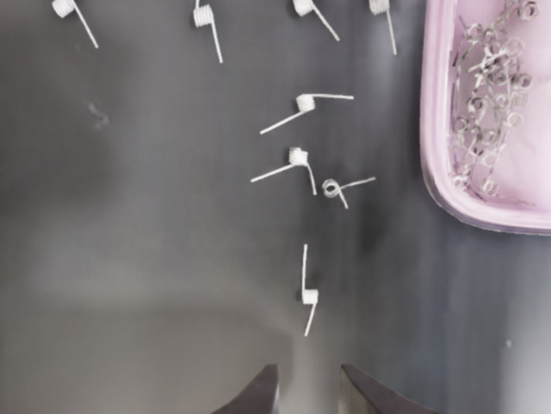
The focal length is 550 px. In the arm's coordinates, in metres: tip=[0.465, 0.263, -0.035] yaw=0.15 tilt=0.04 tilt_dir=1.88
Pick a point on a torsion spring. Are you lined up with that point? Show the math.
Torsion spring: at (301, 159)
Where the gripper would land: (304, 339)
Error right in the image ≈ -0.002 m
Error up in the image ≈ 0.050 m
Image right, in the arm's axes = (cos(yaw), sin(yaw)) = (cos(0.15), sin(0.15)) = (0.989, 0.149)
Image up, in the arm's axes = (-sin(yaw), cos(yaw)) = (-0.149, 0.989)
Move = error right * image right + error up * image up = -0.002 * (0.989, 0.149) + 0.050 * (-0.149, 0.989) = (-0.009, 0.049) m
New position = tip + move = (0.465, 0.263) + (-0.009, 0.049) = (0.456, 0.312) m
Distance to move = sqrt((-0.009)^2 + 0.049^2) = 0.050 m
Lined up (within 0.02 m)? 0.050 >= 0.02, so no
